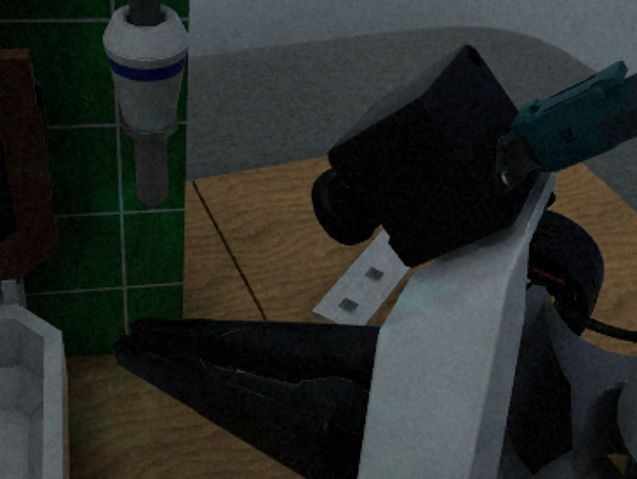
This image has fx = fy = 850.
Input: What's the depth of the white tapered cylinder located at <152, 91> in this frame? Tell me briefly.
Output: The camera sees the white tapered cylinder located at <152, 91> at a depth of 21.7 centimeters.
Input: What's the depth of the rod located at <145, 9> in this frame? Tell me briefly.
Output: The camera sees the rod located at <145, 9> at a depth of 20.7 centimeters.
Input: What's the depth of pixel <263, 164> in this frame? Tell me briefly.
Output: The camera sees pixel <263, 164> at a depth of 50.9 centimeters.
Input: What's the depth of pixel <94, 422> in this frame? Tell me briefly.
Output: The camera sees pixel <94, 422> at a depth of 33.6 centimeters.
Input: What's the depth of pixel <507, 223> in this frame? Tell me briefly.
Output: The camera sees pixel <507, 223> at a depth of 15.6 centimeters.
